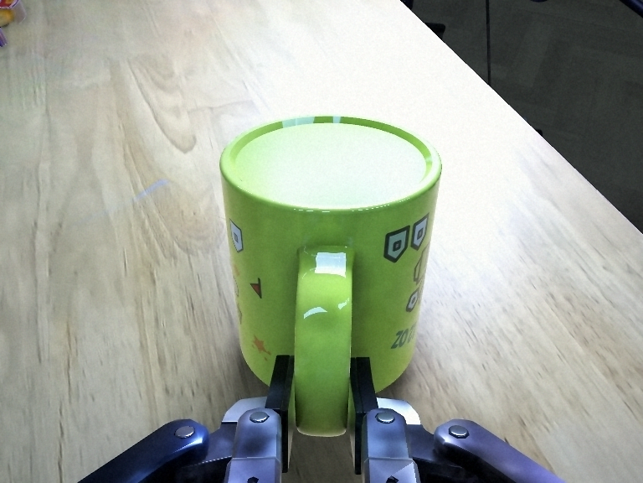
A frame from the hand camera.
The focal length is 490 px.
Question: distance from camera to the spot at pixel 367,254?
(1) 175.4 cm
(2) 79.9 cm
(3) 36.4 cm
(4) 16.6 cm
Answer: (4) 16.6 cm

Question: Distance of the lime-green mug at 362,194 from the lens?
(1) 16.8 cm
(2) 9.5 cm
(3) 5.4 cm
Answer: (1) 16.8 cm

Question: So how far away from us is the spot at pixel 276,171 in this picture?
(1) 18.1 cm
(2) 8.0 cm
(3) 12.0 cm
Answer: (1) 18.1 cm

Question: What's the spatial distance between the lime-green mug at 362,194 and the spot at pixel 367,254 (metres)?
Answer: 0.021 m

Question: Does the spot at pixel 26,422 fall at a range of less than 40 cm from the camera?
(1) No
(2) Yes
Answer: (2) Yes

